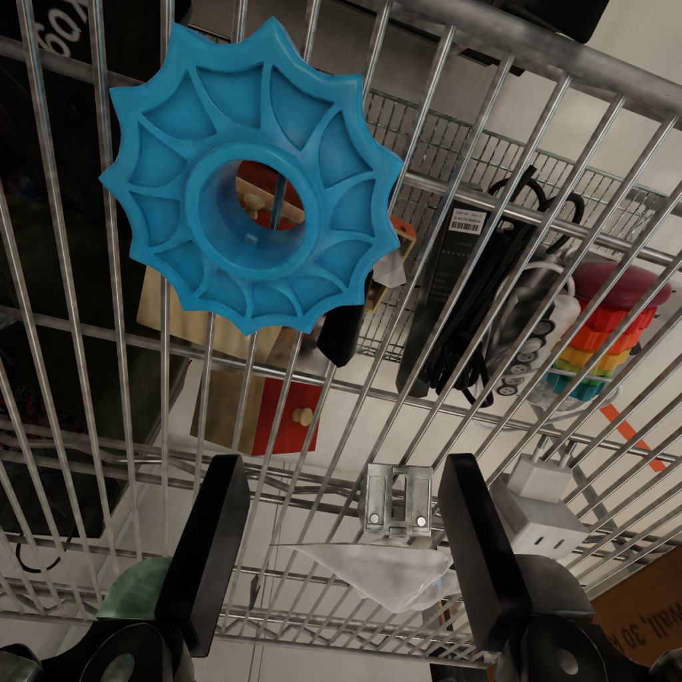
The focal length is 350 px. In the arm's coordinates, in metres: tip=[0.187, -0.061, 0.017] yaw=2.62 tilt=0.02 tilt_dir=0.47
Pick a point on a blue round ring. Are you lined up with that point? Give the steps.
Blue round ring: pixel (174, 163)
Spot straight below the gripper: (343, 336)
Gap right in the image: about -0.045 m
Gap up in the image: about 0.074 m
Image right, in the arm's axes = (cos(yaw), sin(yaw)) = (cos(2.62), sin(2.62)) = (-0.867, 0.498)
Image up, in the arm's axes = (-sin(yaw), cos(yaw)) = (-0.498, -0.867)
Move = gap right * image right + gap up * image up = -0.045 * (-0.867, 0.498) + 0.074 * (-0.498, -0.867) = (0.002, -0.087) m
Goal = tip + move = (0.187, -0.061) + (0.002, -0.087) = (0.189, -0.148) m
Length of the move = sqrt(0.002^2 + (-0.087)^2) = 0.087 m
Lined up (within 0.02 m)? 0.087 >= 0.02, so no
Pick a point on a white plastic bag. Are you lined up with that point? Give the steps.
White plastic bag: pixel (382, 580)
Spot straight below the gripper: (343, 336)
Gap right in the image: about 0.023 m
Gap up in the image: about -0.141 m
Image right, in the arm's axes = (cos(yaw), sin(yaw)) = (cos(2.62), sin(2.62)) = (-0.867, 0.498)
Image up, in the arm's axes = (-sin(yaw), cos(yaw)) = (-0.498, -0.867)
Move = gap right * image right + gap up * image up = 0.023 * (-0.867, 0.498) + (-0.141) * (-0.498, -0.867) = (0.050, 0.134) m
Goal = tip + move = (0.187, -0.061) + (0.050, 0.134) = (0.237, 0.073) m
Length of the move = sqrt(0.050^2 + 0.134^2) = 0.143 m
Lined up (within 0.02 m)? 0.143 >= 0.02, so no
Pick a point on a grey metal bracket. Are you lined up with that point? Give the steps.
Grey metal bracket: pixel (417, 500)
Spot straight below the gripper: (343, 336)
Gap right in the image: about 0.043 m
Gap up in the image: about -0.105 m
Image right, in the arm's axes = (cos(yaw), sin(yaw)) = (cos(2.62), sin(2.62)) = (-0.867, 0.498)
Image up, in the arm's axes = (-sin(yaw), cos(yaw)) = (-0.498, -0.867)
Move = gap right * image right + gap up * image up = 0.043 * (-0.867, 0.498) + (-0.105) * (-0.498, -0.867) = (0.015, 0.112) m
Goal = tip + move = (0.187, -0.061) + (0.015, 0.112) = (0.202, 0.051) m
Length of the move = sqrt(0.015^2 + 0.112^2) = 0.113 m
Lined up (within 0.02 m)? 0.113 >= 0.02, so no
